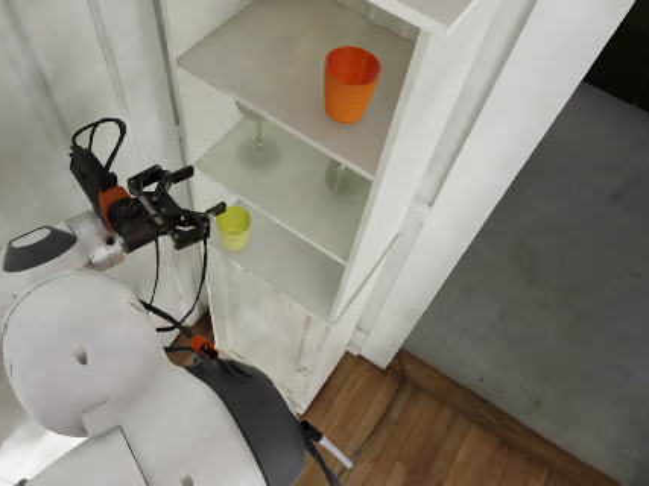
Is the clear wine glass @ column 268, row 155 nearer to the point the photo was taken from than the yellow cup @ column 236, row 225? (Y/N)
Y

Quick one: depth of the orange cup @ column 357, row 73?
29.6 inches

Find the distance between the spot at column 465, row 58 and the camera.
30.0 inches

